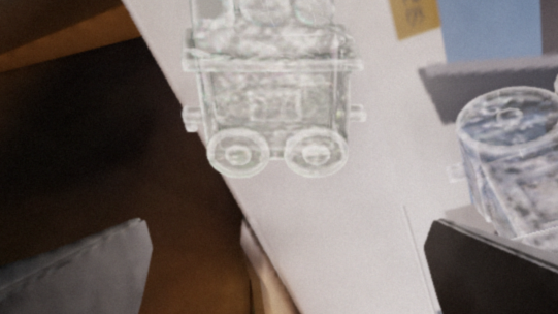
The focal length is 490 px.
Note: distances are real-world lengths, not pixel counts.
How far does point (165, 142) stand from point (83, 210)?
0.229ft

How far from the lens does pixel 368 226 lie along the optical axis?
243mm

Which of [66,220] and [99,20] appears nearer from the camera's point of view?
[66,220]

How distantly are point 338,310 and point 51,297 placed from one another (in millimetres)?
238

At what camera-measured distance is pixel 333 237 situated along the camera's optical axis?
247 millimetres

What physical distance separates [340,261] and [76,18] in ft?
1.303

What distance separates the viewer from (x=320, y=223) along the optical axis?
24.1 cm

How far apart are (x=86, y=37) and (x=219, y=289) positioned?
373 mm

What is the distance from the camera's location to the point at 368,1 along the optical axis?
17.3 cm

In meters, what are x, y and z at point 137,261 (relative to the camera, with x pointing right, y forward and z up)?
(-0.031, 0.108, -0.023)

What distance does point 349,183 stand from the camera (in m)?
0.225

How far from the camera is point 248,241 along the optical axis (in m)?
0.239

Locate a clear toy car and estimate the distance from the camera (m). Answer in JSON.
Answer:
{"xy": [293, 45], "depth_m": 0.152}

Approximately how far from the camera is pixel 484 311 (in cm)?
9.1

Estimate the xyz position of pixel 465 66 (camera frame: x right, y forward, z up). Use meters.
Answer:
(0.072, 0.190, 0.035)

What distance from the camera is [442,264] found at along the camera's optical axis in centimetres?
11.0

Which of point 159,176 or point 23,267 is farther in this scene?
point 159,176

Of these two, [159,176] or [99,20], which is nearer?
[159,176]
